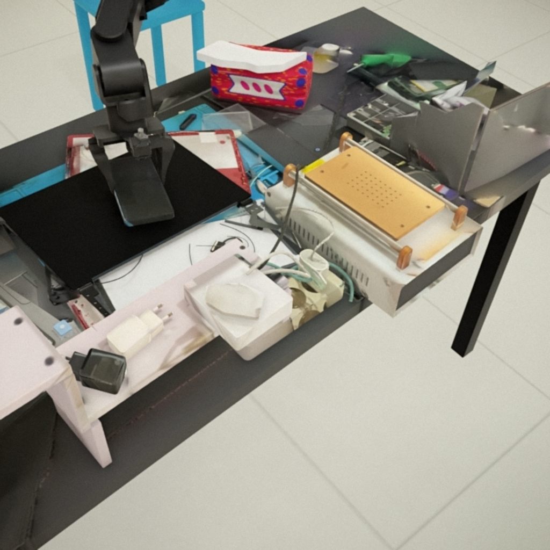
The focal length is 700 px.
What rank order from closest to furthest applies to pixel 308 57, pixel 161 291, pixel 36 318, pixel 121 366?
pixel 121 366, pixel 161 291, pixel 36 318, pixel 308 57

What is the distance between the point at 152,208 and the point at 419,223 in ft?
1.325

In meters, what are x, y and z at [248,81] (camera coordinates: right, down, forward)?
(-0.050, -0.372, 1.347)

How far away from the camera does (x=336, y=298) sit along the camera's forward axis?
3.379 ft

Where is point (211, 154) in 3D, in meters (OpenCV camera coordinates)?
(-0.113, -0.215, 1.250)

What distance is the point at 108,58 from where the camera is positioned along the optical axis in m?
1.004

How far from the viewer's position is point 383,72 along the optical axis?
1.471 meters

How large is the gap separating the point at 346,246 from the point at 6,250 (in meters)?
0.522

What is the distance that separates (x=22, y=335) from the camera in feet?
2.354

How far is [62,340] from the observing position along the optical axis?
3.070 feet

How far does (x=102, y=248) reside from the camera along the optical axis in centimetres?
104.1

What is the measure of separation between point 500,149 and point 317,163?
317 millimetres

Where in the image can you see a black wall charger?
[96,373]

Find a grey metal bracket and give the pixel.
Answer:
(445, 147)

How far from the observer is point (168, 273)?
1030 mm

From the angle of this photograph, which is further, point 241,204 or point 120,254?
point 241,204

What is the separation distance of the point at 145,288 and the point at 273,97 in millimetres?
539

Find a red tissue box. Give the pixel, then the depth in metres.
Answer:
(267, 81), 1.337 metres

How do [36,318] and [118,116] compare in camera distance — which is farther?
[118,116]

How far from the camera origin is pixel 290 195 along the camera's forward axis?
108.3cm
